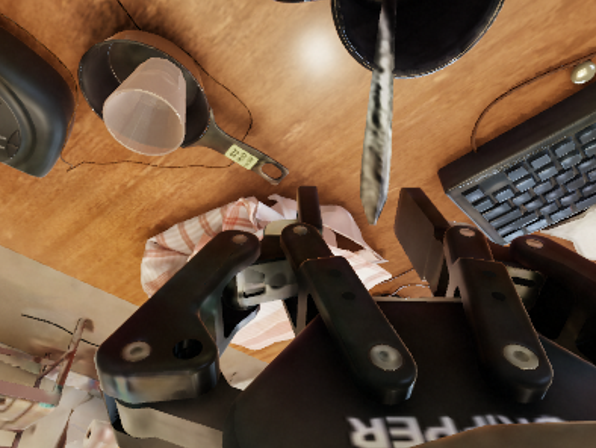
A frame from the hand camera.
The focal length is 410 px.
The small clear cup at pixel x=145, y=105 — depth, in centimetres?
31.5
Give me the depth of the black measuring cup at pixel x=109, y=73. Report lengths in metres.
0.311
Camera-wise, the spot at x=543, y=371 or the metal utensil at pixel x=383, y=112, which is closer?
spot at x=543, y=371
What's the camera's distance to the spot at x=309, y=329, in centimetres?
9.0
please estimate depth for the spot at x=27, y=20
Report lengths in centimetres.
28.8
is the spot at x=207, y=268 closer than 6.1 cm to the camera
No.
